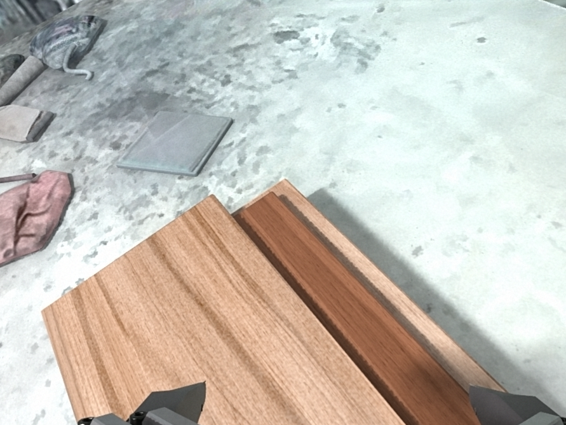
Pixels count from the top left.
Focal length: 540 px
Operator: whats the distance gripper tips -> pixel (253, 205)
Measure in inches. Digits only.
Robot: 11.1
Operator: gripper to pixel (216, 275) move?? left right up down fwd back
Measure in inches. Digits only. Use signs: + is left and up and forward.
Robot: [3.3, 0.8, 8.0]
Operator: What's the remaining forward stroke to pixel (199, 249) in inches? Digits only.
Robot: 8.9
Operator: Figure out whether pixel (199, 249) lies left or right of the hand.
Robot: left
